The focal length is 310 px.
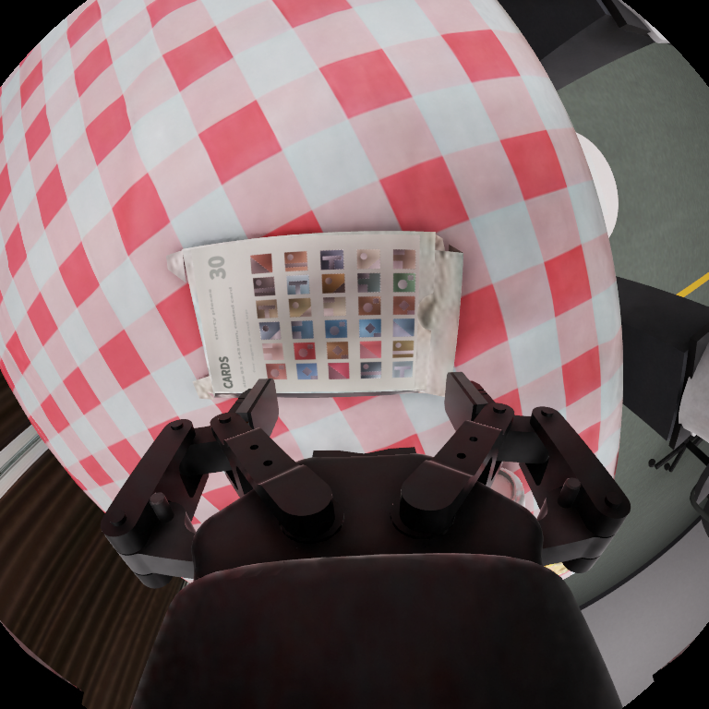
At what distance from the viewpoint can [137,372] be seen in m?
0.195

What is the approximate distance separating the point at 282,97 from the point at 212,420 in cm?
17.3

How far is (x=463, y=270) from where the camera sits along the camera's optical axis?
168mm

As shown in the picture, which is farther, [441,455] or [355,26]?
[355,26]

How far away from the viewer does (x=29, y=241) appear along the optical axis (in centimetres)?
14.6

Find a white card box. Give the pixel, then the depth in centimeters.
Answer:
[265,314], 16.9 centimeters

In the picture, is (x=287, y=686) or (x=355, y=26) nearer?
(x=287, y=686)

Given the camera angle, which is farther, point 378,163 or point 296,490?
point 378,163

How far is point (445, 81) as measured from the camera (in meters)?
0.123

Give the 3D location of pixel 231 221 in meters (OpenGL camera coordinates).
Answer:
(-0.072, 0.078, -0.157)

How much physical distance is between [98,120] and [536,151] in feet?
0.995

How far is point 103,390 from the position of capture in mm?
201

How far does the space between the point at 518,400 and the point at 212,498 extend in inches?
10.77

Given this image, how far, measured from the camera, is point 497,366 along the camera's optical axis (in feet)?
0.627

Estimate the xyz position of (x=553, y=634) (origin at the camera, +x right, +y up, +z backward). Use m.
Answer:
(0.020, -0.029, -0.017)

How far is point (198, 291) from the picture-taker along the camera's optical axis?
0.164 metres

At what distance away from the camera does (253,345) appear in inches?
6.93

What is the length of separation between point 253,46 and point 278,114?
60 millimetres
